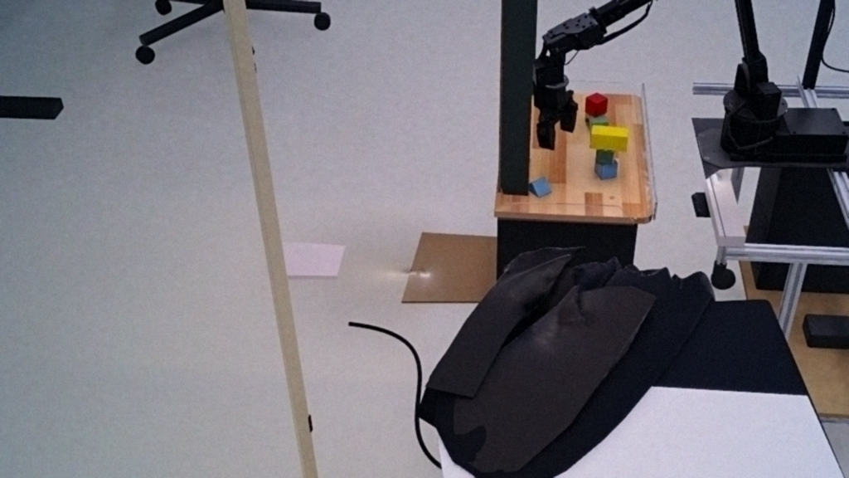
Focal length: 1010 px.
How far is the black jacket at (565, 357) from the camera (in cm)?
140.4
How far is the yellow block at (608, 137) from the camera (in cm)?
162.1
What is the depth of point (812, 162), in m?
1.683
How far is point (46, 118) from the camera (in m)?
2.974
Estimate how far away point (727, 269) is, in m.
2.249
